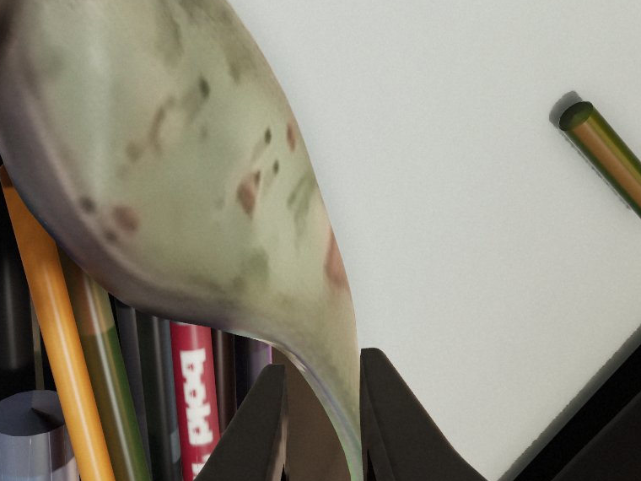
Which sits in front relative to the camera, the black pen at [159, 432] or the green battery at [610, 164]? the black pen
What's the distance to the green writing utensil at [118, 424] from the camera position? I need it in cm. 16.8 cm
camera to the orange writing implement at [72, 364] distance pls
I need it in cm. 16.0 cm
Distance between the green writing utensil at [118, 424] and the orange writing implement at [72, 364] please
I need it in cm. 1.9 cm
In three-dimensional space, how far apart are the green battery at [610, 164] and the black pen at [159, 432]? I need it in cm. 13.8 cm
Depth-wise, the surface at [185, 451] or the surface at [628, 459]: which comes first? the surface at [185, 451]
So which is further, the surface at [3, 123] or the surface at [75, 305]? the surface at [75, 305]
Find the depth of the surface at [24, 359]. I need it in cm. 18.0 cm
